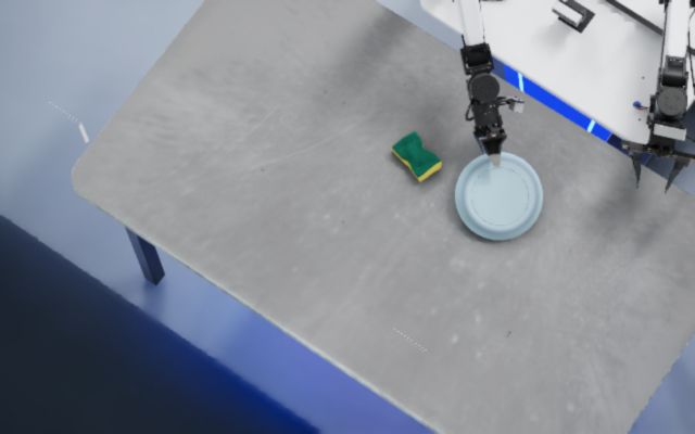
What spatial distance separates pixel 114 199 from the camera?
4.581 m

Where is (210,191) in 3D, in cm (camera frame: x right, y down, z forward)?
(-31.1, -5.8, 458.0)

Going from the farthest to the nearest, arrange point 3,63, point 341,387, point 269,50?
point 3,63
point 341,387
point 269,50

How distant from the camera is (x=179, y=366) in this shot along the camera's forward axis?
17.124 ft

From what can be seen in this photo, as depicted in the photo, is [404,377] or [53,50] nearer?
[404,377]

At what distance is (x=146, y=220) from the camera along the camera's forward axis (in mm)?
4560

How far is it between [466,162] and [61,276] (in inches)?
50.71

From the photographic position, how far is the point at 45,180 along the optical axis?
5413 millimetres

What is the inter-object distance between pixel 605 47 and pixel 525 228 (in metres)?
0.492

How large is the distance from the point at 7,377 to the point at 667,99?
6.348ft

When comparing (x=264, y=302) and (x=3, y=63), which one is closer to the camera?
(x=264, y=302)

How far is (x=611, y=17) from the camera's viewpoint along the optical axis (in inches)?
184.73

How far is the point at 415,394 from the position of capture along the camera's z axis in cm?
439.8

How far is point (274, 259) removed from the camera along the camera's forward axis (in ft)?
14.820

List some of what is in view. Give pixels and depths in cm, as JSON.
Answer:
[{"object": "blue plate", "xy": [514, 191], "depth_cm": 449.1}]

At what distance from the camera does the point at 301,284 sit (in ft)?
14.745

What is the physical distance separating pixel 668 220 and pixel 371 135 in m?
0.697

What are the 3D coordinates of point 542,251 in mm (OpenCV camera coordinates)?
(434, 76, 4504)
